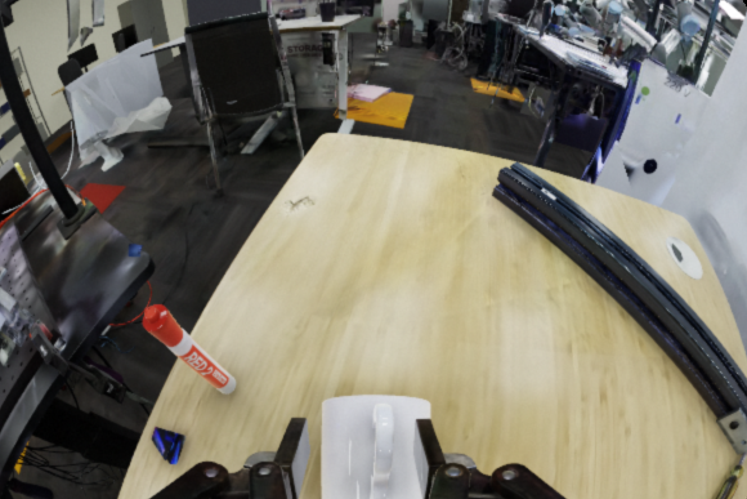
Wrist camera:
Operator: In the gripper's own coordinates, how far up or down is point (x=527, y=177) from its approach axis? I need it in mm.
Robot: 181mm up
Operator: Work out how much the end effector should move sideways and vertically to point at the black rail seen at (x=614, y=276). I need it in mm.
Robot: 291mm right; 56mm up
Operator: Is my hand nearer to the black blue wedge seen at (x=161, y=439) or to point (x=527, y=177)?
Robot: the black blue wedge seen at (x=161, y=439)
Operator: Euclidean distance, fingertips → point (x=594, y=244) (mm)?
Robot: about 316mm
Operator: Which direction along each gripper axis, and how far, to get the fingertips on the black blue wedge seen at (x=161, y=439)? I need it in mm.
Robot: 166mm left; 67mm down; 50mm forward
